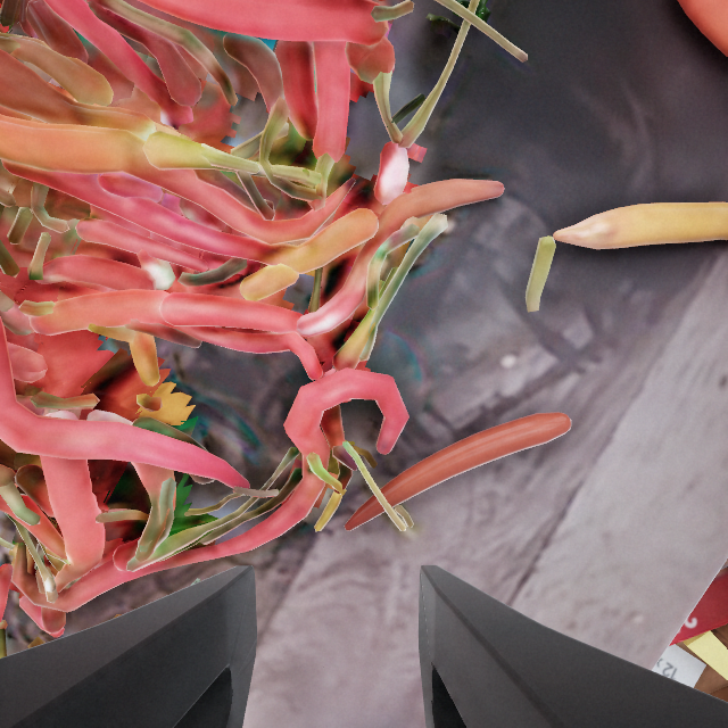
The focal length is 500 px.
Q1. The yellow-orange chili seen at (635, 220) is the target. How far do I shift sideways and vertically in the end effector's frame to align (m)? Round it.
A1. 0.07 meters right, then 0.06 meters up

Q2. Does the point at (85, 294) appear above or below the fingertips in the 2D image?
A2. above

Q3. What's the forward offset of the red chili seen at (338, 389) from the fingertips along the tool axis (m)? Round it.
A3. approx. 0.05 meters

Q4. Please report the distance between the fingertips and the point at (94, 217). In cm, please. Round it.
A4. approx. 10 centimeters

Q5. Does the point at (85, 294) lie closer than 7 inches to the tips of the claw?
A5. yes

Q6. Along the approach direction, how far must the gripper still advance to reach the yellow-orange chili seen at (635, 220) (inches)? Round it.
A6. approx. 2 inches

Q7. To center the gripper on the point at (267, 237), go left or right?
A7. left

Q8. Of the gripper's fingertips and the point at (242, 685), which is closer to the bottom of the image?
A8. the point at (242, 685)

